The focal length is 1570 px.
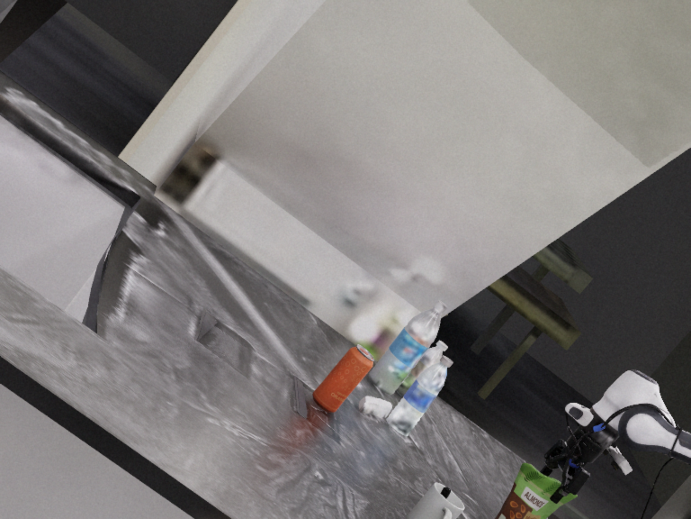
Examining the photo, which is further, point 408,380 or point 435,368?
point 408,380

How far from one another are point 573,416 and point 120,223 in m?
1.173

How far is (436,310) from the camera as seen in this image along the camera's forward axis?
12.922ft

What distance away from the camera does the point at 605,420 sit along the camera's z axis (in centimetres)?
347.7

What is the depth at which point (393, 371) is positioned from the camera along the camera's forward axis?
395.5 cm

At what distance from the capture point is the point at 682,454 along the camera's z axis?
10.958 ft

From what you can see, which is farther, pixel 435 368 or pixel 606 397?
pixel 435 368

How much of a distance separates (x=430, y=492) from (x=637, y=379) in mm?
564

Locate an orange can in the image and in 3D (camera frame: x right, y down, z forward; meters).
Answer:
(330, 390), at (-0.033, 0.291, 3.484)

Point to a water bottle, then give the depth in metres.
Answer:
(417, 395), 3.746 metres

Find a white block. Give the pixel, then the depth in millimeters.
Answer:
[367, 403], 3691 millimeters

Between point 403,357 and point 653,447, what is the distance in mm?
794

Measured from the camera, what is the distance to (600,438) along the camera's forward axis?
3483 mm

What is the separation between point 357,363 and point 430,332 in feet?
1.652

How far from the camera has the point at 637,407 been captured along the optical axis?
11.109 ft

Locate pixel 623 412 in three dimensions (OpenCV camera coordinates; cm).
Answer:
(61.6, 33.7, 346.9)

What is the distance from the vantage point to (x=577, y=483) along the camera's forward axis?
348.0cm

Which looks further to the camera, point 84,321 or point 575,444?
point 575,444

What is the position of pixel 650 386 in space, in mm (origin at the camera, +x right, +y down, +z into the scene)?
(674, 279, 3462)

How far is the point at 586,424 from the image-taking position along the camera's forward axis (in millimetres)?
3495
